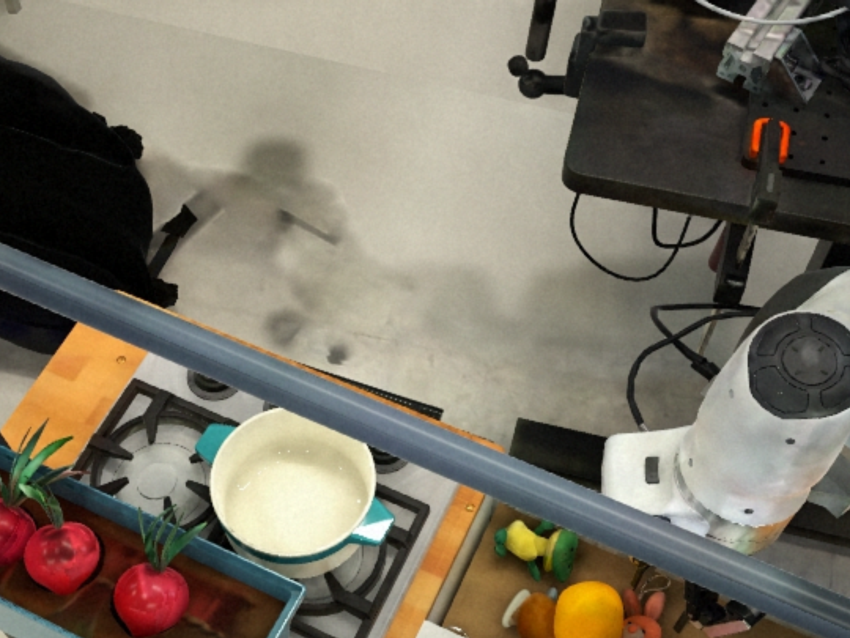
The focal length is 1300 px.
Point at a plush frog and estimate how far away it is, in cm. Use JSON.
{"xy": [534, 547], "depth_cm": 110.6}
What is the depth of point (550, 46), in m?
2.089
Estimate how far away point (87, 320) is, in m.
0.568
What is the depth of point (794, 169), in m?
1.050
